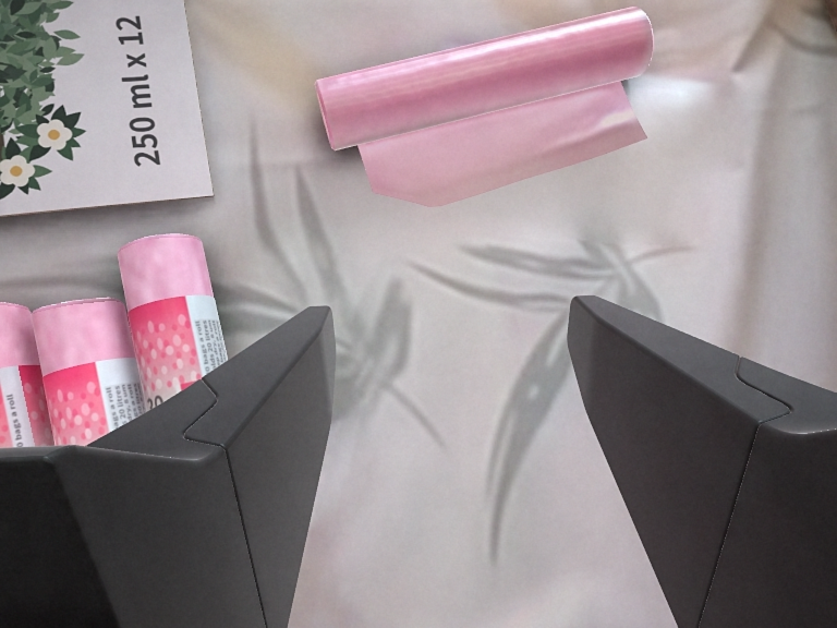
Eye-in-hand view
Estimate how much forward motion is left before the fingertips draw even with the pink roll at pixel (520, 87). 12.8 cm forward.
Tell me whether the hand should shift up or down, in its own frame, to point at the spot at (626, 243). Move the gripper down.
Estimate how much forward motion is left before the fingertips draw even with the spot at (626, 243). 11.5 cm forward.
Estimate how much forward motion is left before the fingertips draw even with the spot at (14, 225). 10.8 cm forward.
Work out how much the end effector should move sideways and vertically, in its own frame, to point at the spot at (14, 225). It's 14.6 cm left and 1.5 cm down in the gripper's frame.
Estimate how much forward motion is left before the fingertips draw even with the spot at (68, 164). 11.5 cm forward.
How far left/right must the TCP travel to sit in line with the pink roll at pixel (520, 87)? It comes to 3.5 cm right.
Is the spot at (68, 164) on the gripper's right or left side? Confirmed: left.
